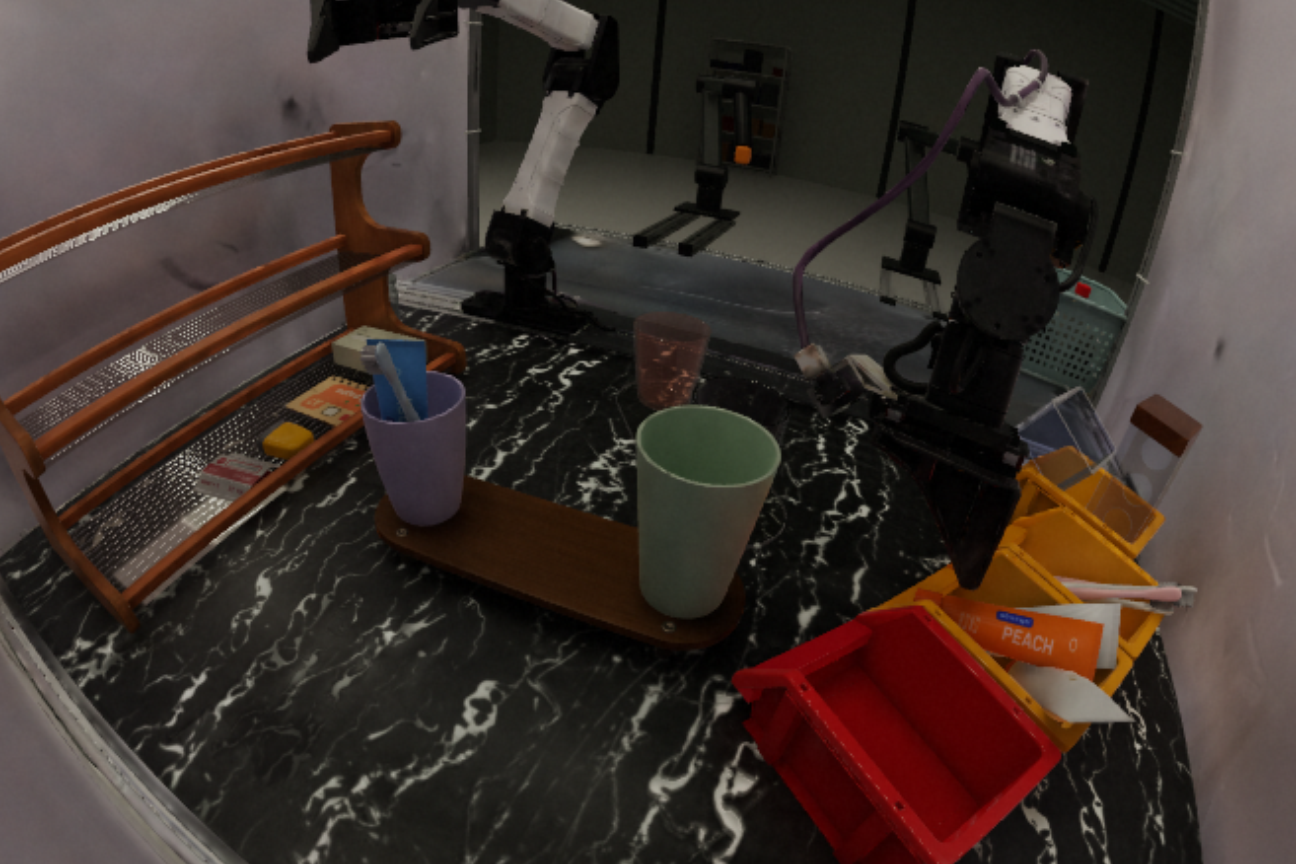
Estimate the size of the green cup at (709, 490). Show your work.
Real span: about 13.9 cm
Edge pixels: (707, 406), (712, 611)
Span in pixels = sqrt((712 - 707)^2 + (611 - 406)^2) = 205 px
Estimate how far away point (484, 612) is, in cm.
44.7
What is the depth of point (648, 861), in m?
0.305
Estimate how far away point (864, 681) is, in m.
0.411
